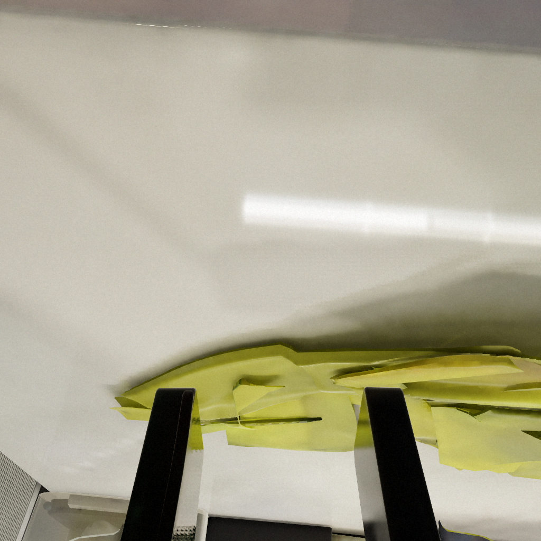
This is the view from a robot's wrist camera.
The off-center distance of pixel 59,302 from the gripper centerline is 7.6 centimeters to the left.
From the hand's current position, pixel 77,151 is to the left.
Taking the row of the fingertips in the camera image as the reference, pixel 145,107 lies above it.
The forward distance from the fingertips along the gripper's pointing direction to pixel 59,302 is 7.5 centimeters.
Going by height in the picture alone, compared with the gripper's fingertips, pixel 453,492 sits lower.
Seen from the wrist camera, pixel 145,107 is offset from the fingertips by 2.9 centimeters to the left.
